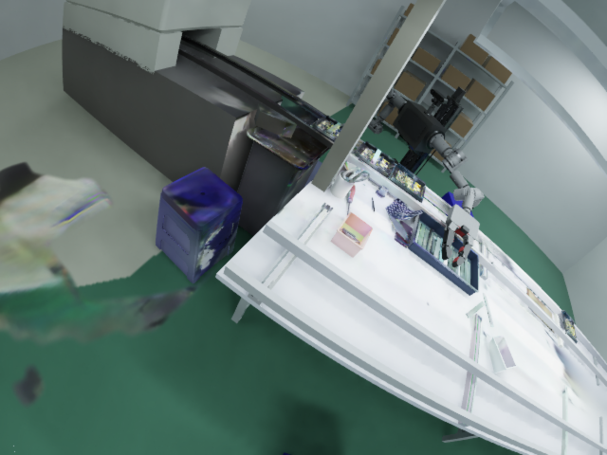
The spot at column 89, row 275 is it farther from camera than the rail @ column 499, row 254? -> No
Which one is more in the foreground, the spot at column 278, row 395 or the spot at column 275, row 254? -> The spot at column 275, row 254
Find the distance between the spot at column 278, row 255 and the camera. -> About 0.90m
